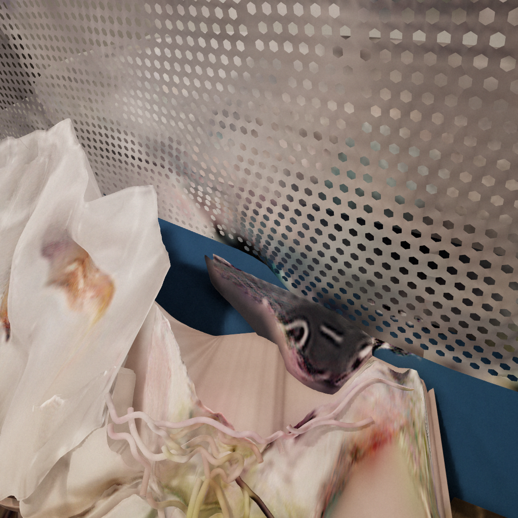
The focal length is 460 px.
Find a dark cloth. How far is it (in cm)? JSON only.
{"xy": [315, 360], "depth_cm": 32.3}
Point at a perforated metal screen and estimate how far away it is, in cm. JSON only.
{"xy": [492, 69], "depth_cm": 19.7}
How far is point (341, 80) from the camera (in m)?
0.244
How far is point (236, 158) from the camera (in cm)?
33.3
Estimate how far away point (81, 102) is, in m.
0.460
